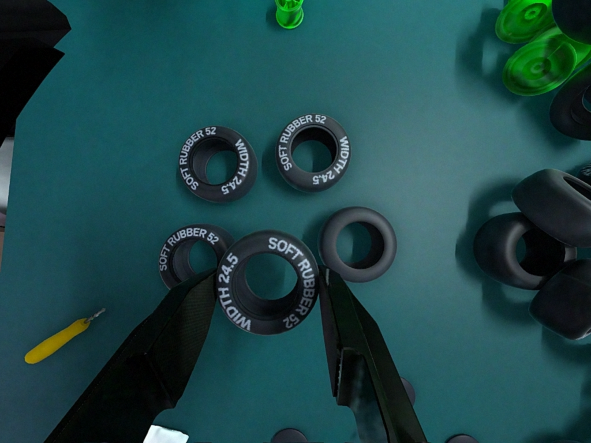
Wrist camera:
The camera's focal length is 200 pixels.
Measured left/right from the fingertips, the green hub at (544,59) sits 6.7 in to the right.
The approach-axis offset between the TCP and the black rubber tire at (322,130) is 2.6 in.
Measured at the fingertips, my distance to the heaped black tire at (529,276) is 6.1 in.
In this camera frame, the fingers aim at the black rubber tire at (322,130) once they move up.
The along-axis distance from the fingertips to the green hub at (544,59) works out to 2.7 in.
The left/right gap between the gripper fingers and the black rubber tire at (322,130) measures 1.3 in to the right.
According to the wrist camera, the green hub at (544,59) sits relative to the claw's center line at 4.4 in up.
